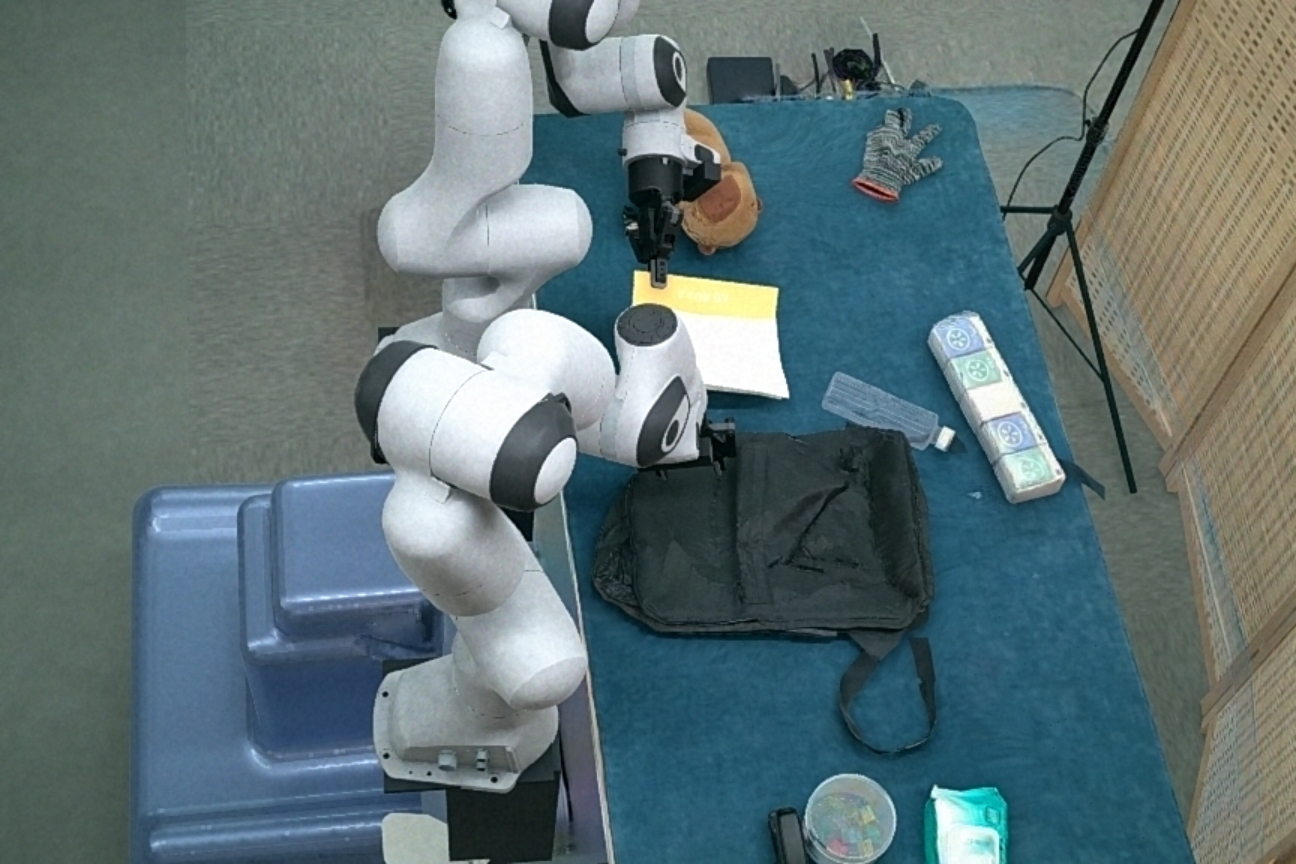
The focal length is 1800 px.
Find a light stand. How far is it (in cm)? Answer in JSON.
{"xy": [1055, 224], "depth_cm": 334.8}
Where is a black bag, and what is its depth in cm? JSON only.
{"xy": [761, 521], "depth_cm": 235.3}
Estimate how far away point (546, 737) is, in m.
2.19
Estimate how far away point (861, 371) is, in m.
2.57
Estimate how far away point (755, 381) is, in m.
2.45
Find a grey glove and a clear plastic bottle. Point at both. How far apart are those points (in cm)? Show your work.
Grey glove: pixel (888, 146), depth ~ 277.9 cm
Clear plastic bottle: pixel (924, 423), depth ~ 247.1 cm
Gap in the image plane ~ 43.1 cm
Depth gap = 277.9 - 247.1 = 30.8 cm
Straight-line distance = sqrt(gap in the image plane**2 + depth gap**2) = sqrt(43.1**2 + 30.8**2) = 53.0 cm
